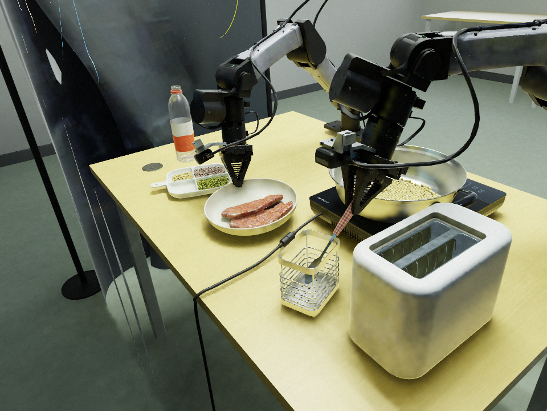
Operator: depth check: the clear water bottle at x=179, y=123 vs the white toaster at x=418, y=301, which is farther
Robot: the clear water bottle
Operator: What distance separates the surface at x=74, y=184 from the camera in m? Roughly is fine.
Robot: 1.67 m
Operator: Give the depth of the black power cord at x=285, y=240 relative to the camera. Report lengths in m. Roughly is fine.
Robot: 0.84 m
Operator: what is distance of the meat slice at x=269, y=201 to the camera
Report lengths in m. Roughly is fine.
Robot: 0.94 m
